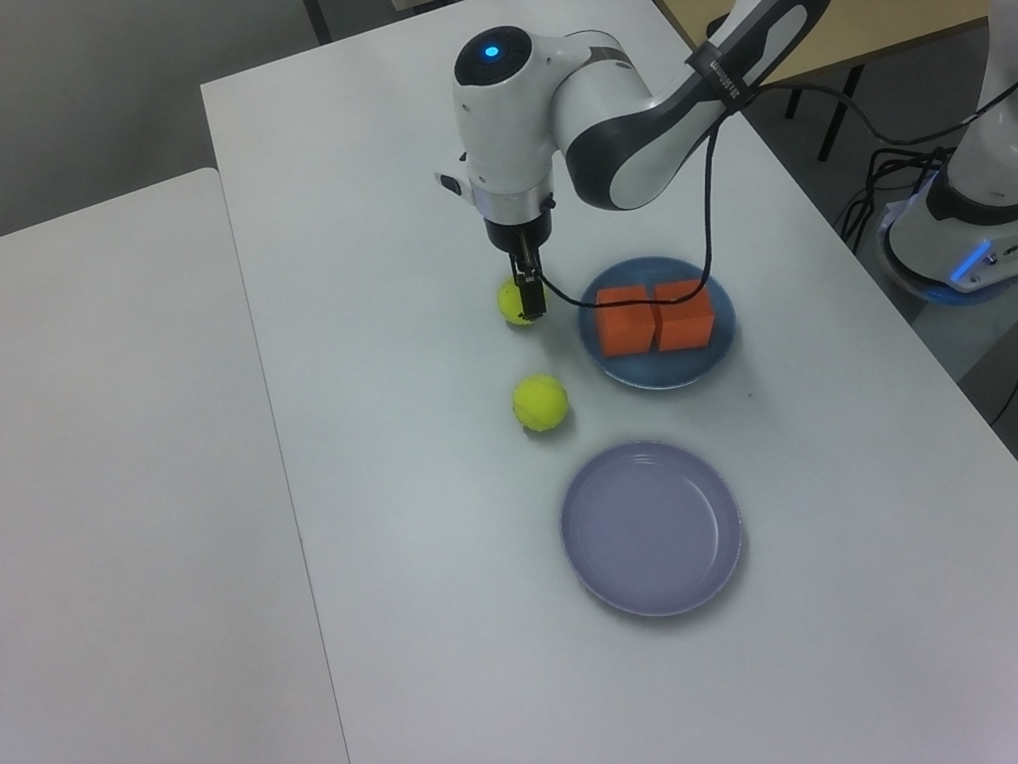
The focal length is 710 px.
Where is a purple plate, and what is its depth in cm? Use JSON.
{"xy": [683, 516], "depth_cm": 79.9}
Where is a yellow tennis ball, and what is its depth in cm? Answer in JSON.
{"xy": [530, 399], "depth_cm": 82.4}
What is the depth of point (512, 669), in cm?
74.7
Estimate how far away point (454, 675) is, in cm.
74.9
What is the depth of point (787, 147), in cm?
205.9
